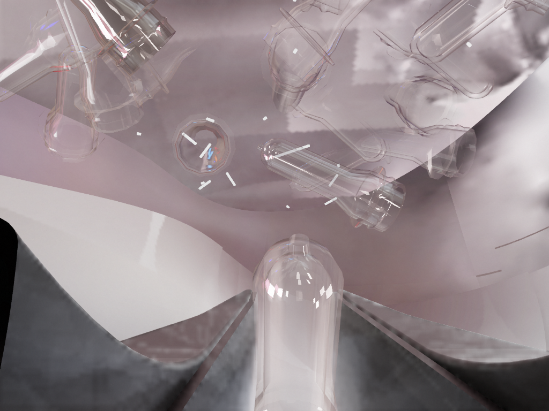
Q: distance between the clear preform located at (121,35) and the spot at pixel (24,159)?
approx. 11 cm

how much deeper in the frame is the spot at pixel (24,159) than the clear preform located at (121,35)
approx. 8 cm

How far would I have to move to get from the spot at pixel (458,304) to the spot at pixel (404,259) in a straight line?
approx. 8 cm

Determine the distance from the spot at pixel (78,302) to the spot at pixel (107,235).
approx. 5 cm

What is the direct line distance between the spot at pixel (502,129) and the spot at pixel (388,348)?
approx. 39 cm

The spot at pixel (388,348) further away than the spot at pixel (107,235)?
no

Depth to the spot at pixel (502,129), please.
approx. 42 cm

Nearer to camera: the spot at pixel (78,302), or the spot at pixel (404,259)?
the spot at pixel (78,302)

